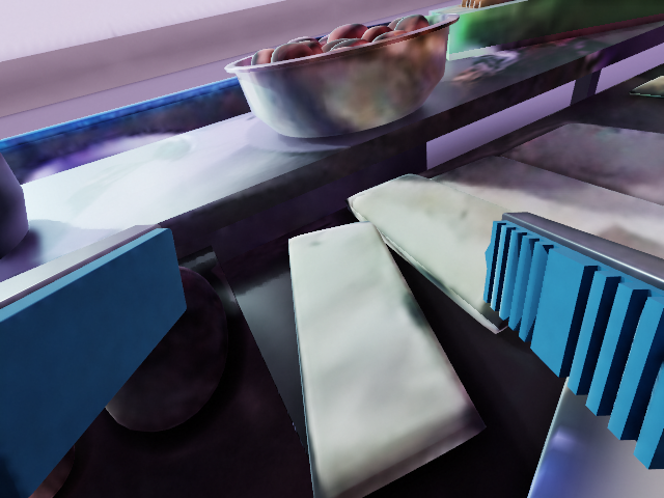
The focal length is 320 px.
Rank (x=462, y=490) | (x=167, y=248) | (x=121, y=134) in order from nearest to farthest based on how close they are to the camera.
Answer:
(x=167, y=248)
(x=462, y=490)
(x=121, y=134)

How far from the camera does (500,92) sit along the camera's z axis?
364mm

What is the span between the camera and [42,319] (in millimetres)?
41

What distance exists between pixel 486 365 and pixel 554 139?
261mm

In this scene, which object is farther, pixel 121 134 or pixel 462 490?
pixel 121 134

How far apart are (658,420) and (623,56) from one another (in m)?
0.614

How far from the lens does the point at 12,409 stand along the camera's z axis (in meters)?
0.037

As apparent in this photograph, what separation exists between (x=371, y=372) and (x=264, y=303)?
0.103 metres

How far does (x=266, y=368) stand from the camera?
356 millimetres

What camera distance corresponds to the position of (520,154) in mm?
305

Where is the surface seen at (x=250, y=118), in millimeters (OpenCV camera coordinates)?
(-120, -192, 479)

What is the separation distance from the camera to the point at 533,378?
0.490ft

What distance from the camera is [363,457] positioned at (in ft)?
0.398

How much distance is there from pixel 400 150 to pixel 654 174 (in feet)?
0.641

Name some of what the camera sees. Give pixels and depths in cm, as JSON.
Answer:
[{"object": "packet", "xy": [343, 307], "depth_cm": 18.1}]

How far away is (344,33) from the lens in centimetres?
38.7

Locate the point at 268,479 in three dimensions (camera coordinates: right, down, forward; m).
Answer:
(-0.053, 0.191, 0.269)

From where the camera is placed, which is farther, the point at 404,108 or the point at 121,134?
the point at 121,134
